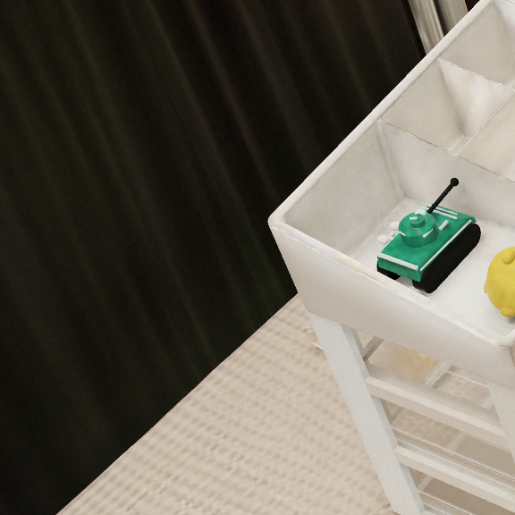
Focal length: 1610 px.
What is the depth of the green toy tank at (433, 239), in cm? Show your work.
True span ≈ 3.9 cm
Opposite edges: (407, 215), (459, 264)
Span in pixels = √((459 - 407)² + (264 - 215)²) = 71 px
Distance from the camera = focal length · true span / span in pixels = 1610 · 3.9 / 71 = 88.4 cm
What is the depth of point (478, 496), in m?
0.90
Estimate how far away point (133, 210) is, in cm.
113.8
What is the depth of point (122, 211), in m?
1.14
